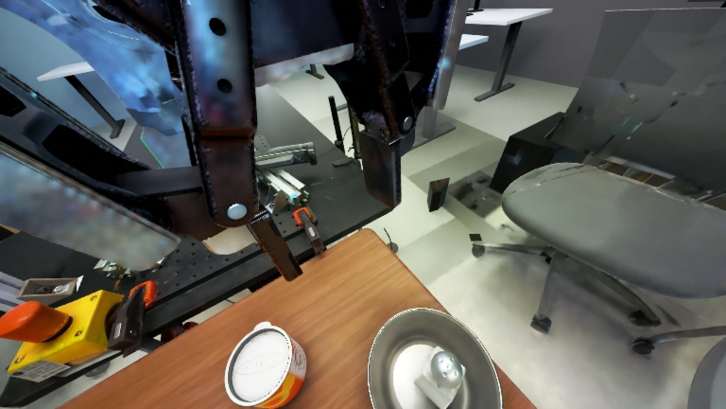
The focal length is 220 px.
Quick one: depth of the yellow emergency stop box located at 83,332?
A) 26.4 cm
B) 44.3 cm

A

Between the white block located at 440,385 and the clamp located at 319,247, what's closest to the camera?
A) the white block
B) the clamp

A

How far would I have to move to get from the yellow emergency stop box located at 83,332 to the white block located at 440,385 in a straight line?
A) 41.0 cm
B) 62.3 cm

A

